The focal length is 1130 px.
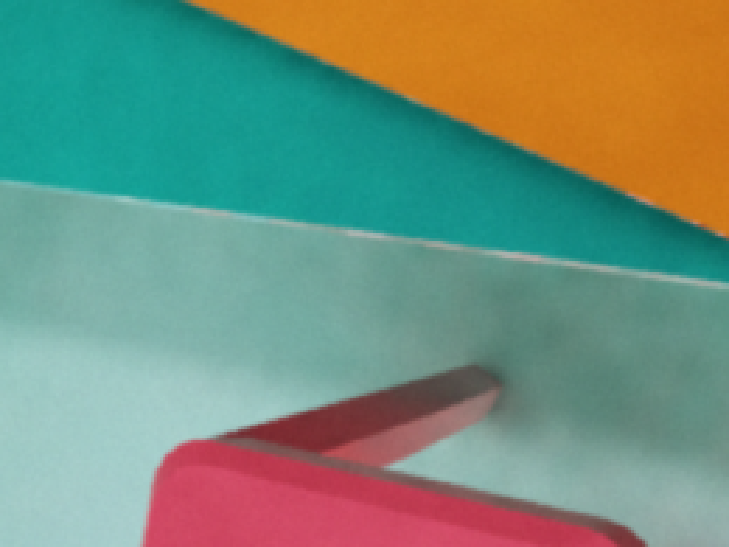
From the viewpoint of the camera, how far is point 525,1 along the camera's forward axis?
20.4cm

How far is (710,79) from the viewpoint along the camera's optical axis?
0.607 ft

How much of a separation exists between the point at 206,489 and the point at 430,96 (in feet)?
1.26

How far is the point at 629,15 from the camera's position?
193mm

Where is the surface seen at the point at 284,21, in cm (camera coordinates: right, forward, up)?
(-1.6, 23.0, 5.1)

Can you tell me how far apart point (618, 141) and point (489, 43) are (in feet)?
0.10

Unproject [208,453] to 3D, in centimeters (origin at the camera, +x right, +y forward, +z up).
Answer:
(-7.5, 56.6, -8.8)

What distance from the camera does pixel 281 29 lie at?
230mm

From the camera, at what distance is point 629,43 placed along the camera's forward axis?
0.633ft

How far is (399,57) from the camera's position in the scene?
216 mm

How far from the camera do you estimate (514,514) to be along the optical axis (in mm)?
480

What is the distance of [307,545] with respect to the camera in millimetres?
525

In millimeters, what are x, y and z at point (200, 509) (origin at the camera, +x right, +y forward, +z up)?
(-79, 560, -114)

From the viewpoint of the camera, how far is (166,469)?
22.75 inches
